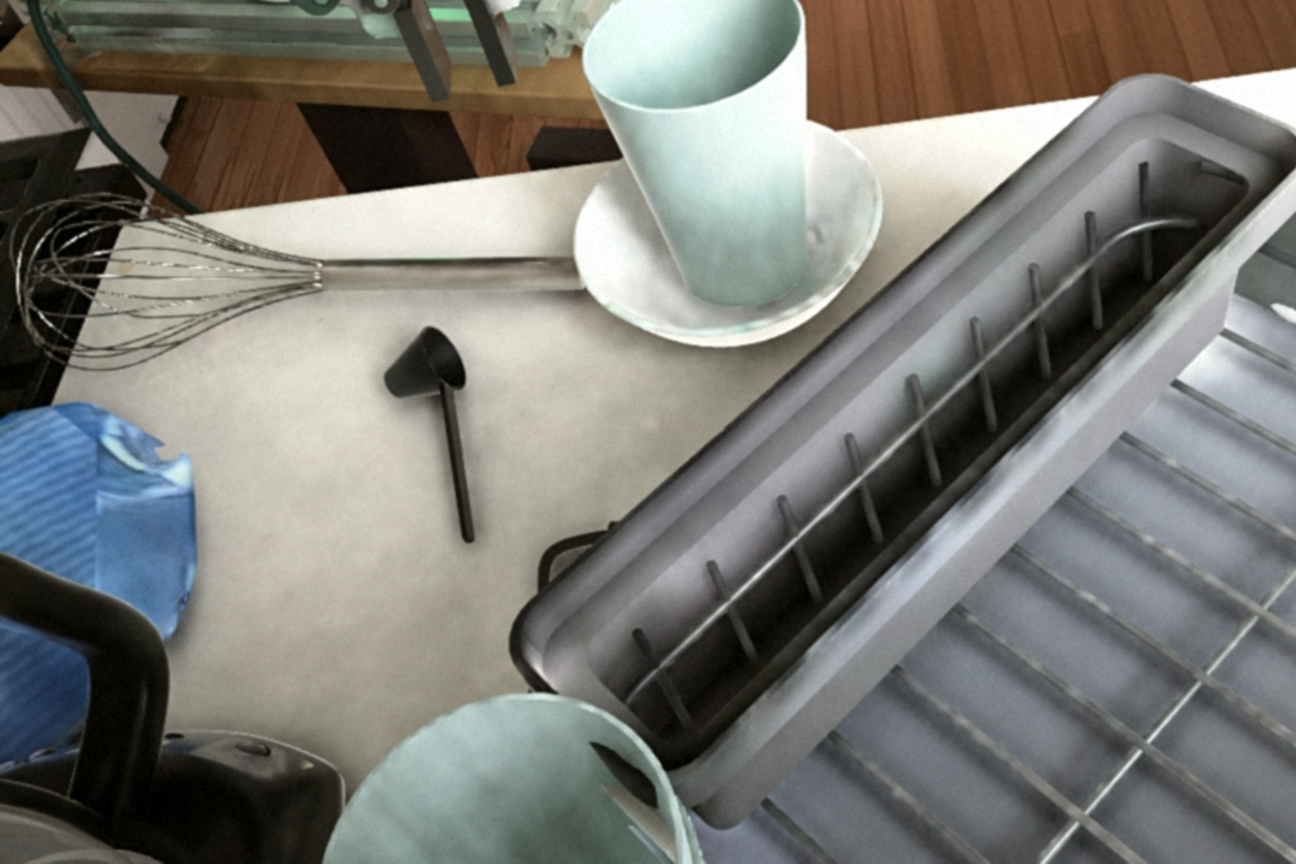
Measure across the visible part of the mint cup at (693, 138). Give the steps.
True span ≈ 7.6 cm
Opposite edges: (616, 139), (804, 137)
Span in pixels = √((804 - 616)² + (139 - 137)²) = 188 px
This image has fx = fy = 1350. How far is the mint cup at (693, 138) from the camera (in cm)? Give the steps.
Depth = focal length · true span / span in pixels = 1350 · 7.6 / 188 = 54.6 cm
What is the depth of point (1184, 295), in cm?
40.1
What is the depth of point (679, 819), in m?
0.31
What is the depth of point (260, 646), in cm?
54.7
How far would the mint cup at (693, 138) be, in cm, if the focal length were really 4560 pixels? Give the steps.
Depth = focal length · true span / span in pixels = 4560 · 7.6 / 188 = 184.3 cm
